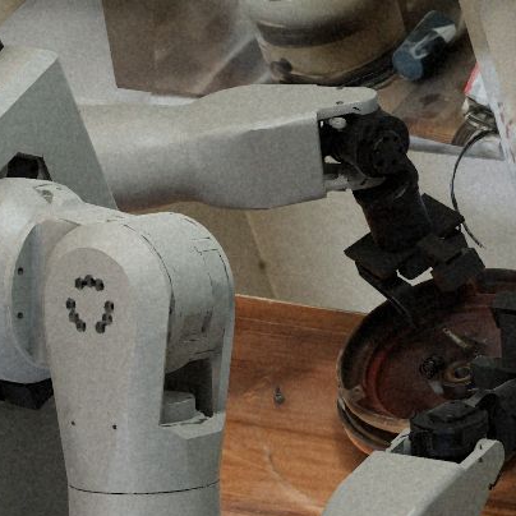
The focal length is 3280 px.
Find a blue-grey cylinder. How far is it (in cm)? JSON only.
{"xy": [424, 46], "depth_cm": 324.4}
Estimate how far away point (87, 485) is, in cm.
242.4
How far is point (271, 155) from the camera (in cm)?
303.8
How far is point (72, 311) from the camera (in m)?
2.412
